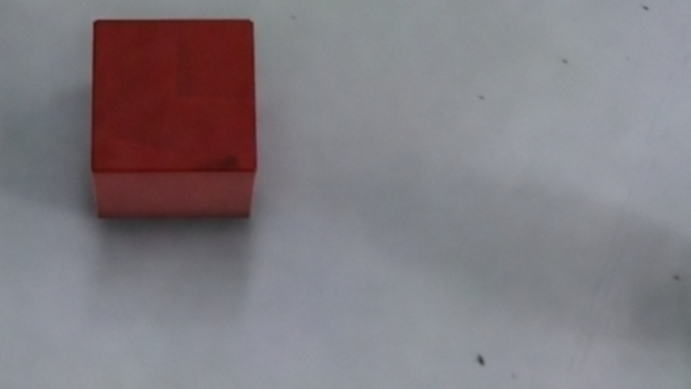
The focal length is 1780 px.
What would you say the width of the red cube near (196,80) is? Roughly is fine. Reply in plain English.
I'd say 5 cm.
Need depth of the red cube near (196,80) from the camera. Roughly is fine. Reply in plain English.
It's roughly 54 cm from the lens.
